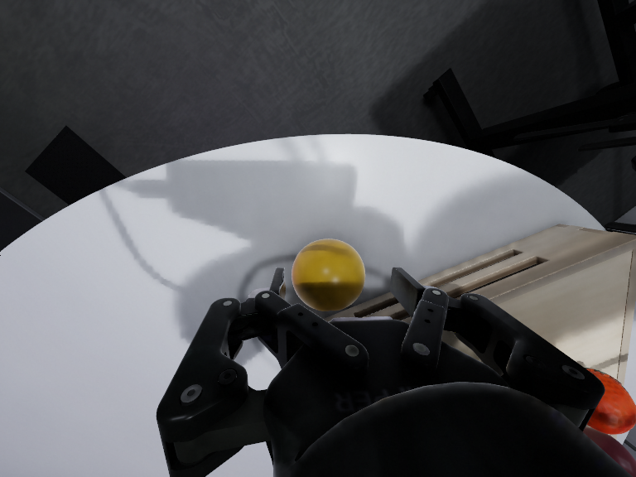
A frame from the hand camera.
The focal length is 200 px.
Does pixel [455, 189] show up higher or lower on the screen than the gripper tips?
higher
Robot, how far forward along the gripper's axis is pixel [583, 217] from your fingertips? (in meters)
0.031
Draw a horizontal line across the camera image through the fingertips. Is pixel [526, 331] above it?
no
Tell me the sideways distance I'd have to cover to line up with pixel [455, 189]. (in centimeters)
right by 11.6
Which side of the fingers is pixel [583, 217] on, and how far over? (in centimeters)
right by 26.9
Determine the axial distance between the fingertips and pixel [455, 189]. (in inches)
1.0
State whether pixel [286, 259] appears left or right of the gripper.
left
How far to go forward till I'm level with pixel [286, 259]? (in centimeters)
2.0
